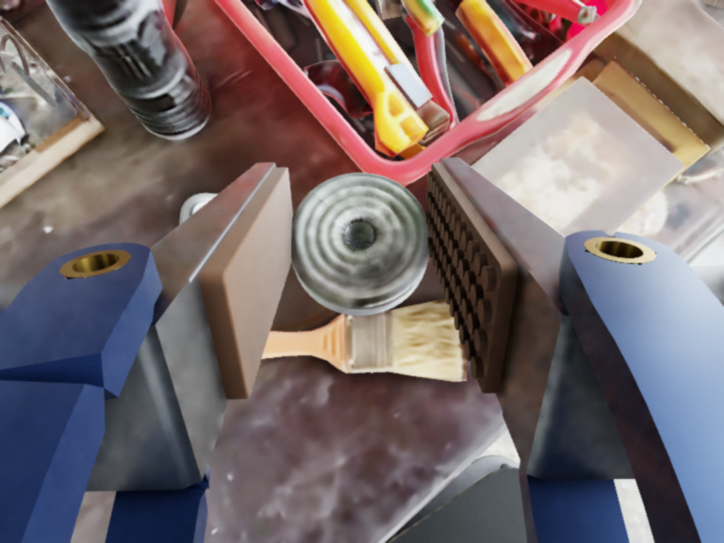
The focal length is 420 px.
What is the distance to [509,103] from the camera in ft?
0.799

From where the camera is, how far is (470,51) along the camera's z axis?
12.01 inches

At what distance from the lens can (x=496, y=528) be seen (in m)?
0.596

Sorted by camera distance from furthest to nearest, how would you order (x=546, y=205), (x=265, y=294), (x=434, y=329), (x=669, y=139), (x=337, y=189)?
(x=669, y=139), (x=434, y=329), (x=546, y=205), (x=337, y=189), (x=265, y=294)

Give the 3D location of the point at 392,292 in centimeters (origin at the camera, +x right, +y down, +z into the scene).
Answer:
(0.7, 0.5, 9.4)

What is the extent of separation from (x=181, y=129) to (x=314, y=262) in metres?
0.260

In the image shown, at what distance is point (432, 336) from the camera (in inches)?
10.48

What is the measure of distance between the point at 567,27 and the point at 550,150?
0.146 metres

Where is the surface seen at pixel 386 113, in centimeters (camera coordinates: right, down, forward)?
(1.4, -9.1, 24.5)

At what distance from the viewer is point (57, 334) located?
0.030 metres

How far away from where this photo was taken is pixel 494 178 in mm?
222

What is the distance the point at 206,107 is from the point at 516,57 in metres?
0.220

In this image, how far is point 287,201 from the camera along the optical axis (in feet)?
0.312

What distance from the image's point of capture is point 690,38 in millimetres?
295

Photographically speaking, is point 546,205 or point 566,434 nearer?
point 566,434

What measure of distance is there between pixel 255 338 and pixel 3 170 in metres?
0.327

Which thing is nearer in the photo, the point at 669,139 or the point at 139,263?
the point at 139,263
